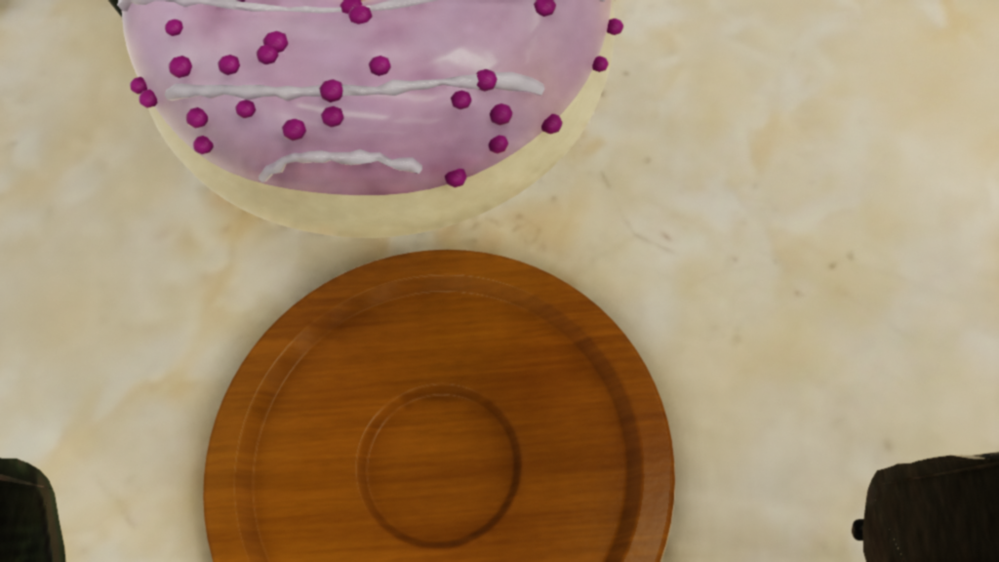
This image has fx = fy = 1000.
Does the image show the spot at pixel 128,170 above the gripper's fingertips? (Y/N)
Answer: Y.
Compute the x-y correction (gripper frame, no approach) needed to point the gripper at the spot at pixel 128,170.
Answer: Left by 0.100 metres, down by 0.036 metres.
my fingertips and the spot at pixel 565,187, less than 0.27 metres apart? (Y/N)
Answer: Y.
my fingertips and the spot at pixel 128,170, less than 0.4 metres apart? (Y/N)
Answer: Y.
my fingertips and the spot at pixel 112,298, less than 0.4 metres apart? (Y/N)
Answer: Y.
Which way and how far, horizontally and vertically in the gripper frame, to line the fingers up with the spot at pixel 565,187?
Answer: Right by 0.022 metres, down by 0.037 metres.
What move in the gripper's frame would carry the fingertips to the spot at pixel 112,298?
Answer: Left by 0.098 metres, down by 0.059 metres, forward by 0.146 metres.
